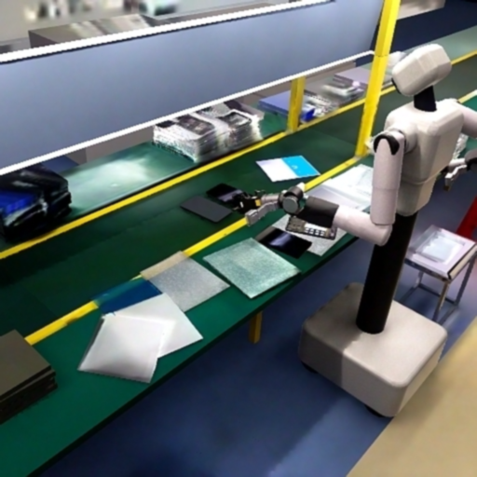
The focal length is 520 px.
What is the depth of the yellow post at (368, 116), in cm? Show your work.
Physical span ≈ 49.5 cm
Edge pixels: (360, 159), (381, 56)
Span in the image = √((381 - 360)² + (159 - 56)²) = 105 px
Distance from the camera = focal length × physical span / span in the image = 520 × 49.5 / 105 = 245.1 cm
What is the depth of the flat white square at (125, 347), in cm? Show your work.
Physical span ≈ 20.3 cm
Edge pixels: (90, 341), (158, 353)
Span in the image = √((158 - 90)² + (353 - 341)²) = 69 px
Distance from the camera = focal length × physical span / span in the image = 520 × 20.3 / 69 = 153.0 cm
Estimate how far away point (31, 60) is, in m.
1.18
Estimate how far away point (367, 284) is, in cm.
221.8
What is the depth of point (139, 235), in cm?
197.7
